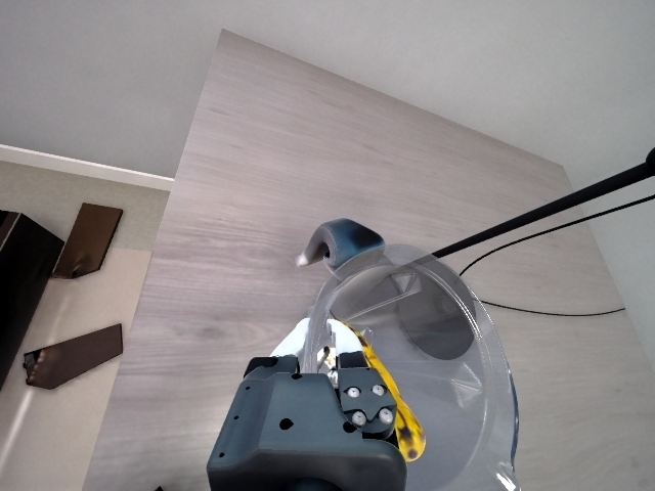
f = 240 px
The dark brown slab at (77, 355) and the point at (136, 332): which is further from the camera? The dark brown slab at (77, 355).
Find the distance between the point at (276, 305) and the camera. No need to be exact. Approximately 14 in.
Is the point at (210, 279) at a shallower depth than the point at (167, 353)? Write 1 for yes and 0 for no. 0
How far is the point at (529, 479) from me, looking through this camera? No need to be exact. Approximately 16 in.
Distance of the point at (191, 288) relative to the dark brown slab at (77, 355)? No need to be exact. Approximately 33 in.
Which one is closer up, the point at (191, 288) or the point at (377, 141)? The point at (191, 288).
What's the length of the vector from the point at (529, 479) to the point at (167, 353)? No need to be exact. Approximately 24 in.
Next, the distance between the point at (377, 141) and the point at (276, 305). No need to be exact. Approximately 17 in.
